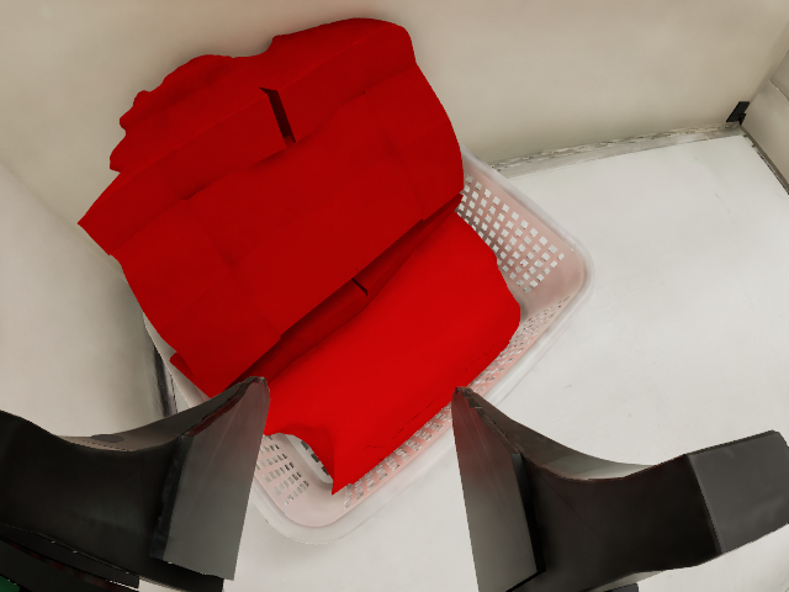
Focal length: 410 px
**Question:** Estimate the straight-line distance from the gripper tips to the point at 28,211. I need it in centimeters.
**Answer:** 36.2 centimeters.

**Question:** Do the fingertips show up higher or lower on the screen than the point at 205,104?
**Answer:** Lower.

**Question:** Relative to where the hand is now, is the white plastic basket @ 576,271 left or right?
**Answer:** Right.

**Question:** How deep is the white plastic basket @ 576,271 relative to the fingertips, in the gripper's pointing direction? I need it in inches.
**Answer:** 7.2 inches.

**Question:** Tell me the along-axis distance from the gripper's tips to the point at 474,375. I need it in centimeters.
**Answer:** 12.6 centimeters.

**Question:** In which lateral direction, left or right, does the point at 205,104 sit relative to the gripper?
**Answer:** Left.

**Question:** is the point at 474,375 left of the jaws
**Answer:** No.

